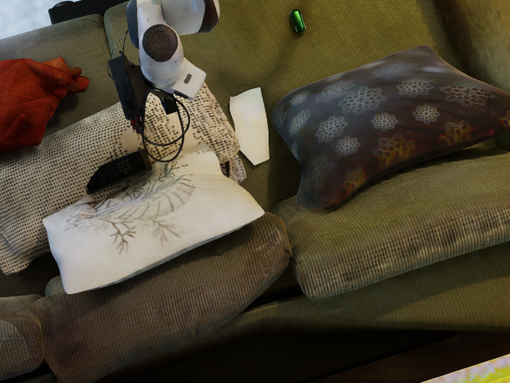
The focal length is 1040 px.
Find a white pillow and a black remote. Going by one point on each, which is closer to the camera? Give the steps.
White pillow: pixel (121, 250), depth ≈ 201.3 cm
Black remote: pixel (124, 167), depth ≈ 233.6 cm
Compare the depths: 201.3 < 233.6
Answer: white pillow
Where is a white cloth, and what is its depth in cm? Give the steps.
Pixel: (249, 125)
Opposite edges: (243, 92), (258, 163)
Span in the image = √((258 − 243)² + (163 − 92)²) = 73 px
Real span ≈ 18.2 cm
Depth = focal length × real span / span in the image = 1040 × 18.2 / 73 = 259.3 cm
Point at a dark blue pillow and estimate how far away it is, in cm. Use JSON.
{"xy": [340, 143], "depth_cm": 223.2}
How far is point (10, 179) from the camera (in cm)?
234.3
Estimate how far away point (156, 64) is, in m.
1.99
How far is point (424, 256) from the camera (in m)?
2.02
